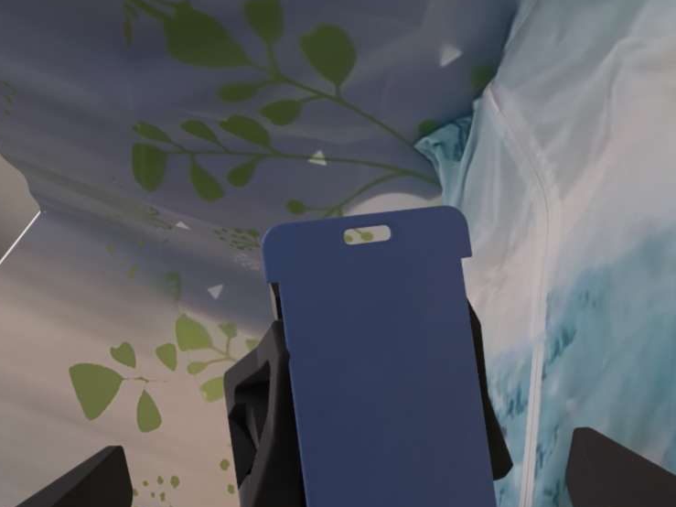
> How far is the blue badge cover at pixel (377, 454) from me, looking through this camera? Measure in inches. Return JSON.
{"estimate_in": 6.6}
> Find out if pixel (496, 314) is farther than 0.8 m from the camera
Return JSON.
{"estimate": false}
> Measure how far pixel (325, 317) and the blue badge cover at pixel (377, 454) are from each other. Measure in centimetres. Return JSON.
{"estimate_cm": 4.5}
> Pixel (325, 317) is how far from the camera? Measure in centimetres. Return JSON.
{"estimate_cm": 16.7}
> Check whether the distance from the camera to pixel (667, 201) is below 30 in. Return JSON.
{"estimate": true}
